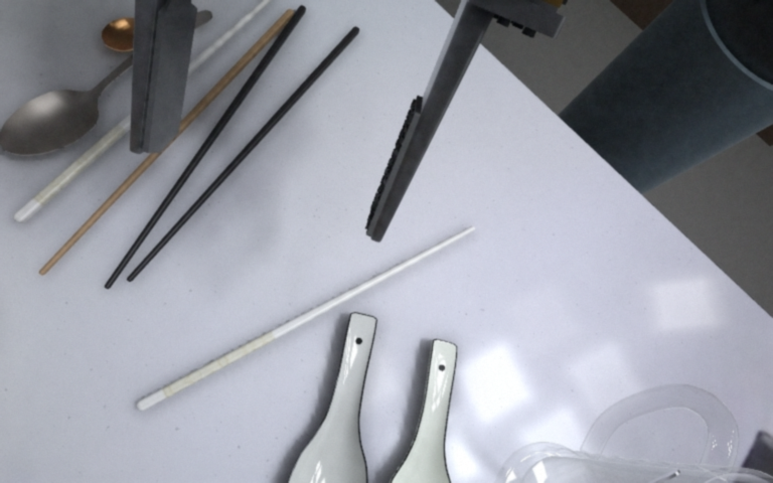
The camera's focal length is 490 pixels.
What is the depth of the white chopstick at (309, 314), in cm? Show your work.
True size ≈ 22.6 cm
Edge pixels: (136, 408), (474, 226)
Size in the image = √((474 − 136)² + (408 − 226)²) = 384 px
Distance from the camera = focal length × true size / size in the image = 490 × 22.6 / 384 = 28.8 cm
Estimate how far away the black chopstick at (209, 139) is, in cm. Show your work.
True size ≈ 23.3 cm
Edge pixels: (105, 288), (304, 6)
Size in the image = √((304 − 105)² + (288 − 6)²) = 345 px
Distance from the camera = focal length × true size / size in the image = 490 × 23.3 / 345 = 33.1 cm
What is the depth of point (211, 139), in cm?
31.0
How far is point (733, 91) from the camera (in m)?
0.484
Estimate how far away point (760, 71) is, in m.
0.466
